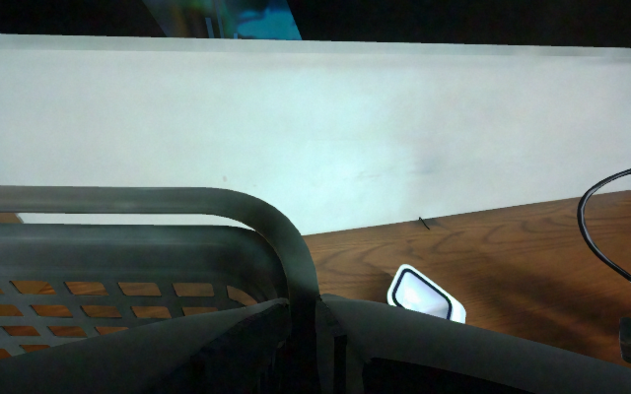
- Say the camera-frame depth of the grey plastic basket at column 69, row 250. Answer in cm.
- 13.4 centimeters
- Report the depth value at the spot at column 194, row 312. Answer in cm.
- 38.1 centimeters
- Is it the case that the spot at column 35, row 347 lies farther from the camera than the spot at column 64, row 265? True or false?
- true
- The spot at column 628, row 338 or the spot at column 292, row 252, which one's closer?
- the spot at column 292, row 252
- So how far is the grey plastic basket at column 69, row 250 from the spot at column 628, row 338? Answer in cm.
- 46.7 centimeters
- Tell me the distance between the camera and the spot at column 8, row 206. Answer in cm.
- 11.9 centimeters
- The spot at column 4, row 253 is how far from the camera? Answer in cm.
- 13.7 centimeters
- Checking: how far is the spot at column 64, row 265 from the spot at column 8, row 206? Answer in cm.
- 4.3 centimeters
